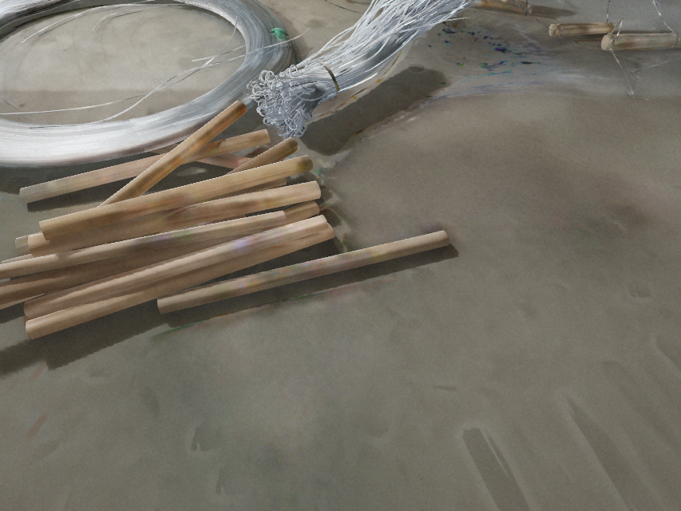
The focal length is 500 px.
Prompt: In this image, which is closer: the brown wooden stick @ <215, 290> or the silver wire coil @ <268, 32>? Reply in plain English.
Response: the brown wooden stick

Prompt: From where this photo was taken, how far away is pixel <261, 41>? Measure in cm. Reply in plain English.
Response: The depth is 59.2 cm.

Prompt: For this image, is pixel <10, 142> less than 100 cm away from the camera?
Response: yes

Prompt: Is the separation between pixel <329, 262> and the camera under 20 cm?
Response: no

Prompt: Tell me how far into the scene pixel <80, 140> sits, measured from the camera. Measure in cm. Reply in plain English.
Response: Pixel <80, 140> sits about 46.3 cm away.

